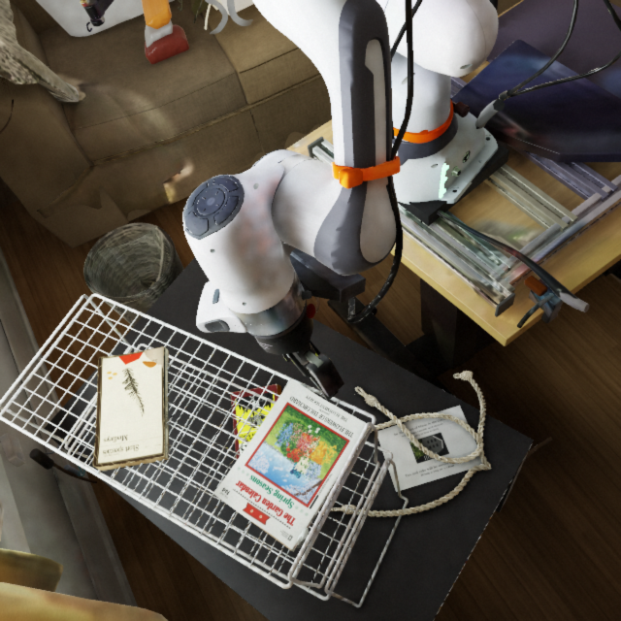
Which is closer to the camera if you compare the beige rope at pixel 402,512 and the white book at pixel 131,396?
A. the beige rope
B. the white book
B.

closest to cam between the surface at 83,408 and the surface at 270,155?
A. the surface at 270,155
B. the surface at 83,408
A.

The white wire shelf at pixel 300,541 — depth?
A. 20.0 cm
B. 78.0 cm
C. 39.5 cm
B.

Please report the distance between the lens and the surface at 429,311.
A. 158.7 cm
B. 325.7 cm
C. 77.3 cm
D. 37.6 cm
A.

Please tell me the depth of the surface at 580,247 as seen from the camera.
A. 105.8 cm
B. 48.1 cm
A.

